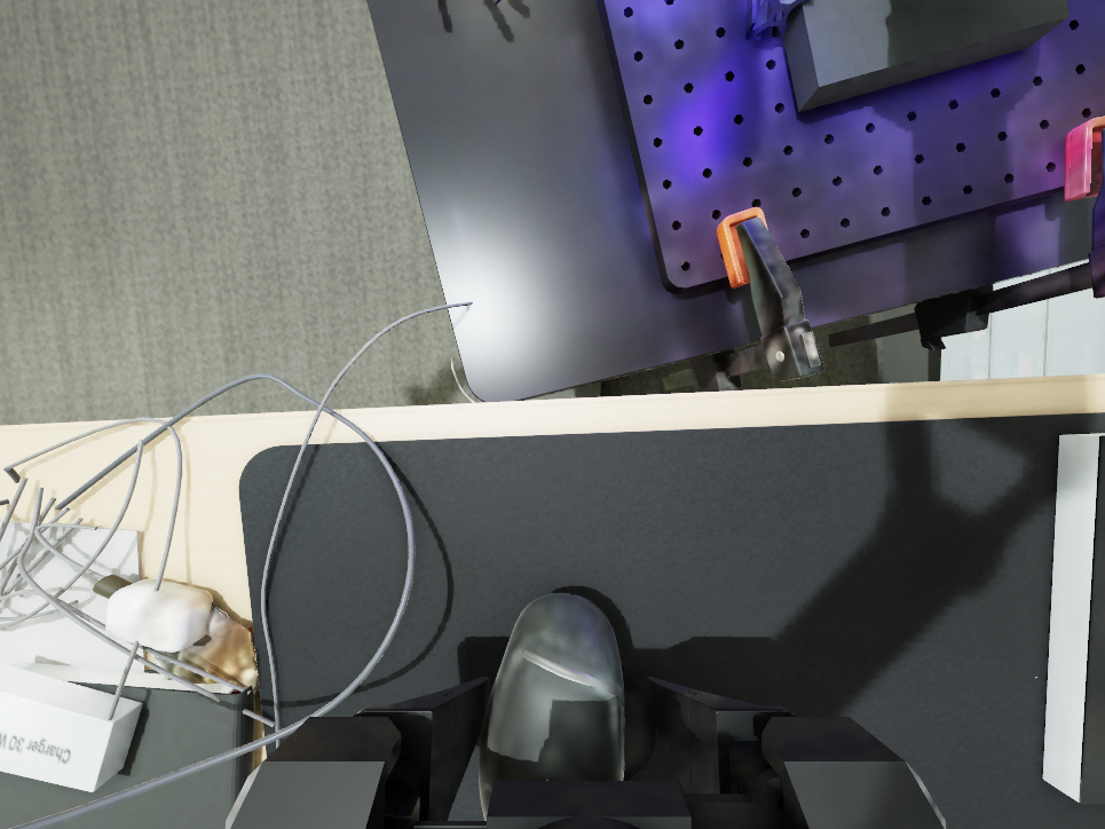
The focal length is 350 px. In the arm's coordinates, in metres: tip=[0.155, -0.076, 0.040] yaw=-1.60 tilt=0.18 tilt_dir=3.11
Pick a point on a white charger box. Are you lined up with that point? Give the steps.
White charger box: pixel (29, 707)
Spot straight below the gripper: (568, 645)
Error right in the image ≈ -0.294 m
Error up in the image ≈ -0.019 m
Image right, in the arm's axes = (cos(yaw), sin(yaw)) = (cos(-1.60), sin(-1.60)) = (-0.029, -1.000)
Image up, in the arm's axes = (-sin(yaw), cos(yaw)) = (1.000, -0.029)
Move = error right × image right + error up × image up = -0.294 × (-0.029, -1.000) + (-0.019) × (1.000, -0.029) = (-0.010, 0.295) m
Goal = tip + move = (0.155, -0.076) + (-0.010, 0.295) = (0.145, 0.219) m
Length of the move = √((-0.010)² + 0.295²) = 0.295 m
Lined up (within 0.02 m)? 0.295 ≥ 0.02, so no
